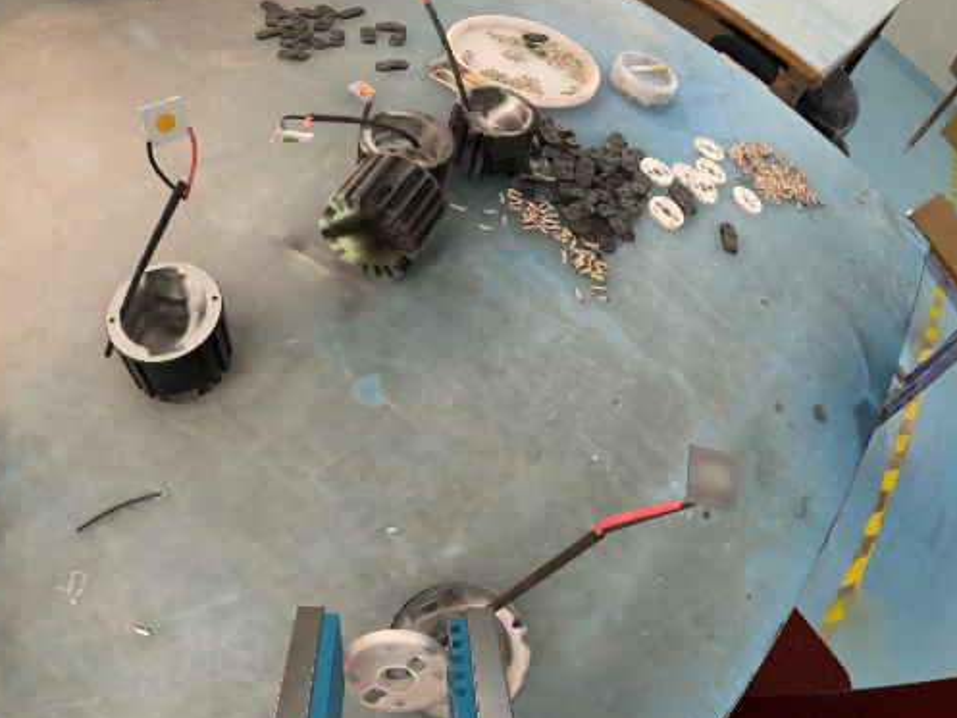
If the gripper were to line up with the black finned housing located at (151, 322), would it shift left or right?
left

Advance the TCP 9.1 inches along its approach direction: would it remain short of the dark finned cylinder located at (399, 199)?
no

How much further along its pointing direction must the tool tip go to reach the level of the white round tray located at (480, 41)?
about 16.0 inches

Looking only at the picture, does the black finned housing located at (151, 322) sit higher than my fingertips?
yes

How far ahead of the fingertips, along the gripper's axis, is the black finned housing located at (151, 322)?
about 6.2 inches

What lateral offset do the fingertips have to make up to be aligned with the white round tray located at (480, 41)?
right: 2.3 inches

